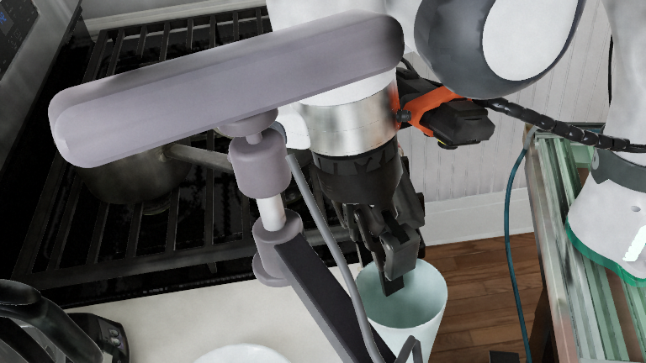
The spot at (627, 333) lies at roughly 70.1 cm from the camera.
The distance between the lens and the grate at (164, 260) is 73.0 cm.
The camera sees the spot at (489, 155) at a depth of 178.7 cm.
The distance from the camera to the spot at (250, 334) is 67.8 cm.
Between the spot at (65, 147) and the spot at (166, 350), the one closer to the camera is the spot at (65, 147).
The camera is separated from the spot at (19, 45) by 91.5 cm.
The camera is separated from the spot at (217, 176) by 95.4 cm.
